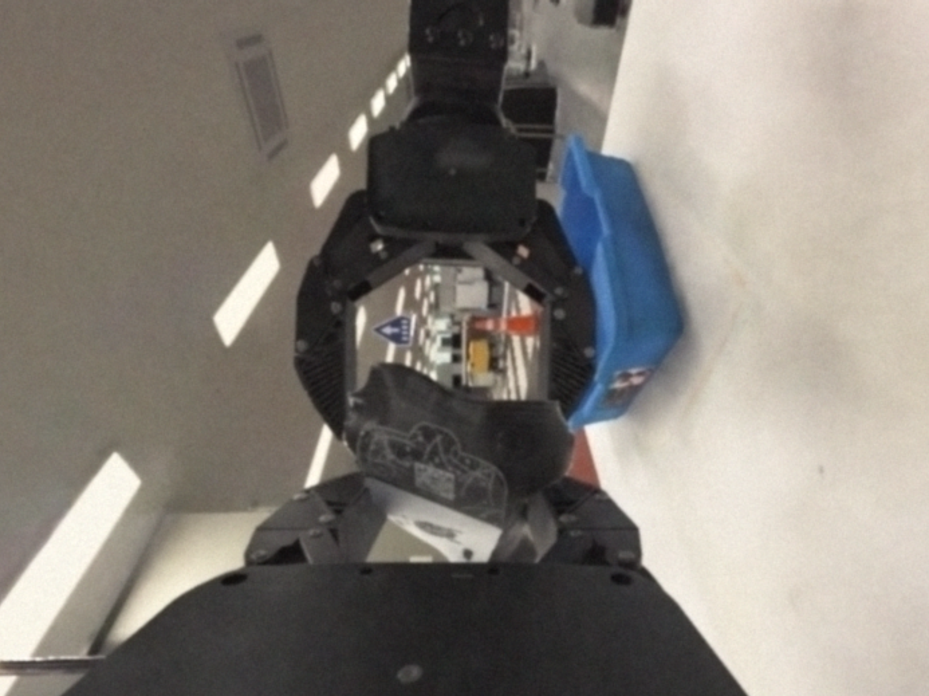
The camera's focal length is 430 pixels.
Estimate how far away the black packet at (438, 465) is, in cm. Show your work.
Actual span ≈ 7.0 cm
Opposite edges: (344, 442), (541, 490)
Span in pixels = √((541 − 344)² + (490 − 442)²) = 203 px
Depth = focal length × actual span ÷ span in pixels = 430 × 7.0 ÷ 203 = 14.8 cm
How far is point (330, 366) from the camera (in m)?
0.210
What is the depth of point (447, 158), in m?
0.200
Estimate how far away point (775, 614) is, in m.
0.292
